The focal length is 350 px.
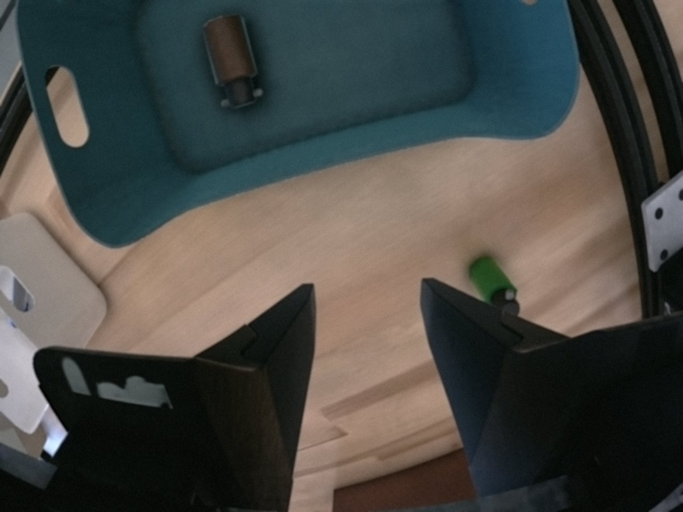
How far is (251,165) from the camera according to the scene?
0.162 meters

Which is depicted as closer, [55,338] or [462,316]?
[462,316]

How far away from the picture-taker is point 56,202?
20.0 cm

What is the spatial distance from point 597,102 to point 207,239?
0.255m

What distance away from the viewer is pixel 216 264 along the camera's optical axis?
21.6 cm

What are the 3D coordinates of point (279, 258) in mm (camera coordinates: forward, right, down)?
(212, -38, 2)

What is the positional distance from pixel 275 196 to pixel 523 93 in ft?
0.454

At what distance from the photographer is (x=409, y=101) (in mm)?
167

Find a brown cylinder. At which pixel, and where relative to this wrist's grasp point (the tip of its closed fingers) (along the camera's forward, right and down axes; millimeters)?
[229, 40], offset (29, -61, -115)

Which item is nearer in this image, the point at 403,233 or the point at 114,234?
the point at 114,234

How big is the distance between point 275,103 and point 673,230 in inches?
10.53

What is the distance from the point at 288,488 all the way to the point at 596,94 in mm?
233

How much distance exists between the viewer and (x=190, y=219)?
0.665ft

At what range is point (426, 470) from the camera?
0.297 metres

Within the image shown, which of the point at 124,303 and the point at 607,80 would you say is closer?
the point at 607,80

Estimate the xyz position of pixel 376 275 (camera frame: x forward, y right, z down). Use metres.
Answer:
(0.214, 0.022, 0.012)

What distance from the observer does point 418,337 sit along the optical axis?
23.5cm

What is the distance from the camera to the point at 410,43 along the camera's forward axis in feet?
0.503
